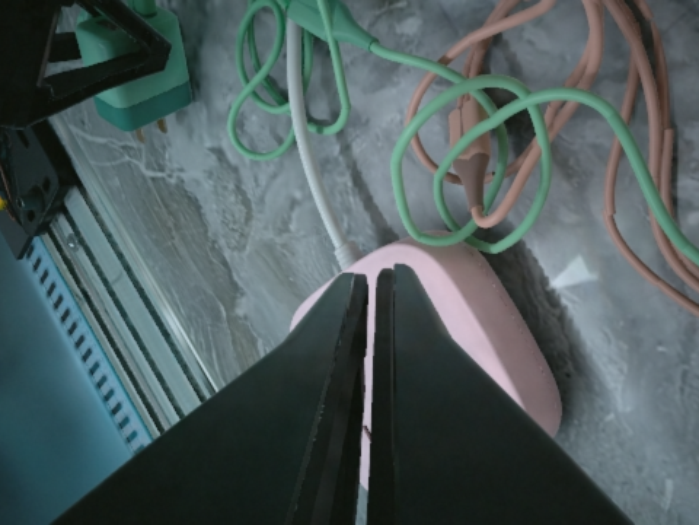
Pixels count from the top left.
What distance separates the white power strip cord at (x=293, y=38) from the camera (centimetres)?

26.9 cm

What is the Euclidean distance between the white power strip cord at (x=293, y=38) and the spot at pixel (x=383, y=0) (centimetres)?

3.9 cm

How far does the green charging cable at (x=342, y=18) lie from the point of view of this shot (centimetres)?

23.7 cm

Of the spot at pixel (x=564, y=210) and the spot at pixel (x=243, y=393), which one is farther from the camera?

The spot at pixel (x=564, y=210)

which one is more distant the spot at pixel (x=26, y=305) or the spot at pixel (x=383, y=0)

The spot at pixel (x=26, y=305)

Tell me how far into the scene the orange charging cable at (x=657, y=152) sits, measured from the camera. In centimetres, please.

20.0 cm

